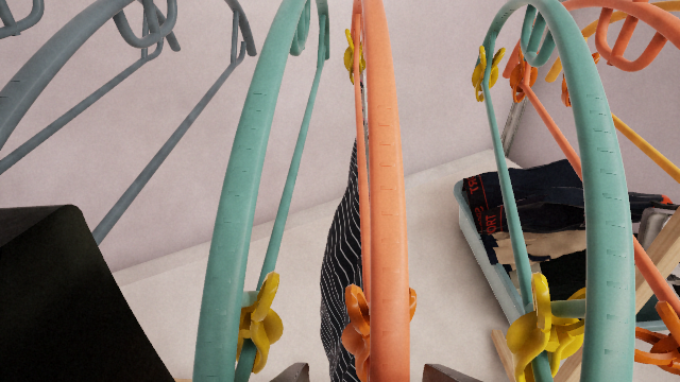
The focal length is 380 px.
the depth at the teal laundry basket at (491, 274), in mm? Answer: ~651 mm
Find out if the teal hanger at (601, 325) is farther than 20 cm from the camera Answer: no
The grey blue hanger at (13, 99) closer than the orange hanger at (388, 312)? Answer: no
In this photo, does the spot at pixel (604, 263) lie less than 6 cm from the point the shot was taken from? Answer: no
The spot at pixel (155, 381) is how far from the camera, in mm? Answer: ~24 mm
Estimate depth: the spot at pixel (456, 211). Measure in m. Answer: ~0.835 m
